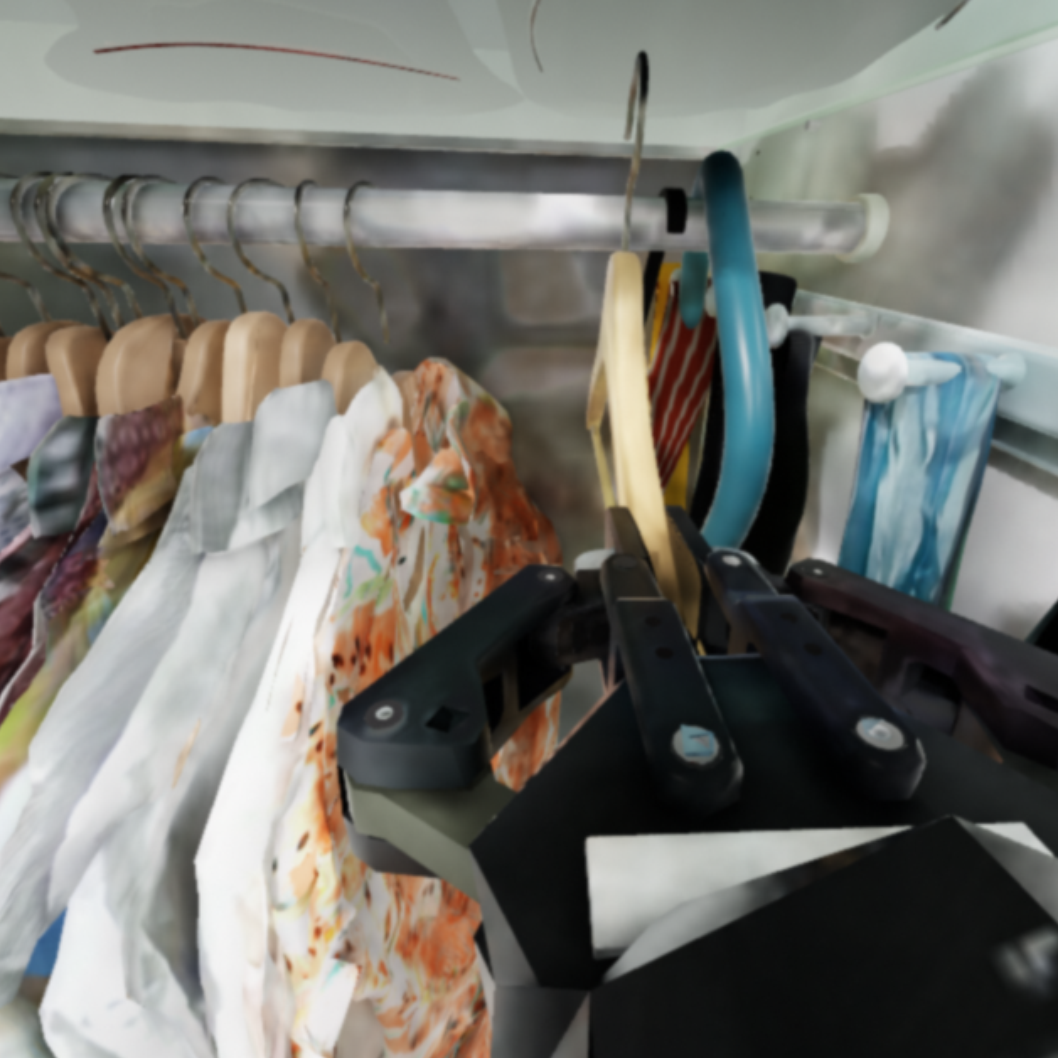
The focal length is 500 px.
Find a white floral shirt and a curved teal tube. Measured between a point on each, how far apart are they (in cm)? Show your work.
White floral shirt: pixel (256, 986), depth ≈ 17.6 cm
Curved teal tube: pixel (735, 280), depth ≈ 20.4 cm
Difference across the image ≈ 31.2 cm
Depth difference = 20.4 − 17.6 = 2.8 cm
Total distance = √(difference across the image² + depth difference²) = √(31.2² + 2.8²) = 31.3 cm
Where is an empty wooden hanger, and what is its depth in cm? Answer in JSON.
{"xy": [635, 428], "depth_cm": 18.3}
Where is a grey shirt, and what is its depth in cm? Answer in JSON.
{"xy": [155, 693], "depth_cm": 18.0}
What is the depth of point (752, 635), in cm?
9.6
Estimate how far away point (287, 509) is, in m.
0.230
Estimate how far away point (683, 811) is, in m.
0.063
